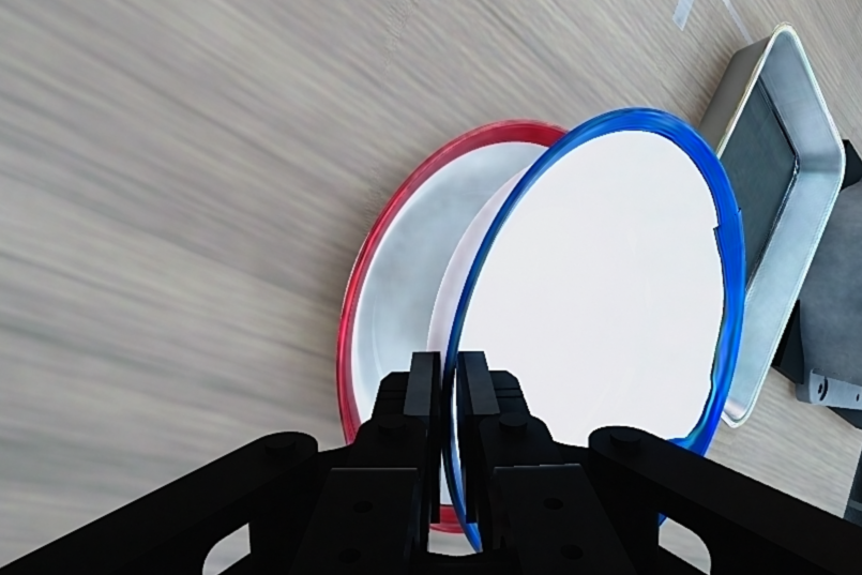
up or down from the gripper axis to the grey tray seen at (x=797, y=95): up
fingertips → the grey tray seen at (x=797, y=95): 32cm
